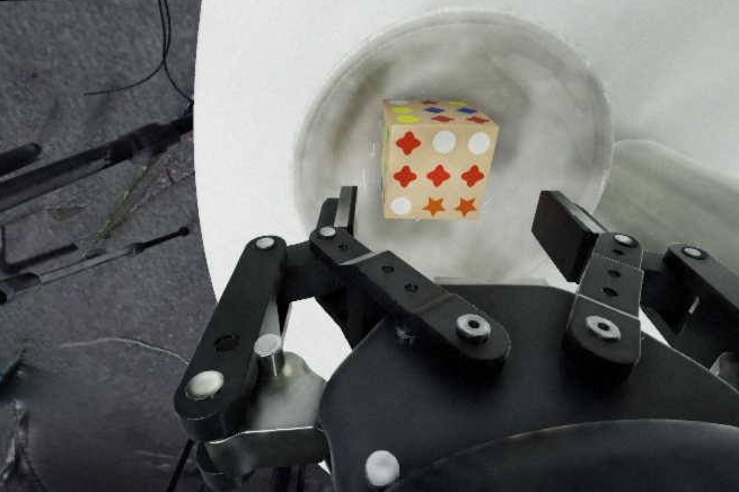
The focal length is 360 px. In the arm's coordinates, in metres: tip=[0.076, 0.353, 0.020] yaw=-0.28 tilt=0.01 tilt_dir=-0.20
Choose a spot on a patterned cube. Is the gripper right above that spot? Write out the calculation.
Patterned cube: pixel (443, 161)
Spot straight below the gripper: (433, 180)
Offset right in the image ≈ 0.004 m
Offset up in the image ≈ 0.011 m
Image right, in the arm's axes = (cos(yaw), sin(yaw)) = (cos(-0.28), sin(-0.28)) = (0.961, -0.276)
Image up, in the arm's axes = (-sin(yaw), cos(yaw)) = (0.276, 0.961)
Move = offset right × image right + offset up × image up = 0.004 × (0.961, -0.276) + 0.011 × (0.276, 0.961) = (0.007, 0.009) m
Target = tip + move = (0.076, 0.353) + (0.007, 0.009) = (0.083, 0.362) m
Length of the move = √(0.007² + 0.009²) = 0.011 m
Lined up (within 0.02 m)? 0.011 < 0.02, so yes
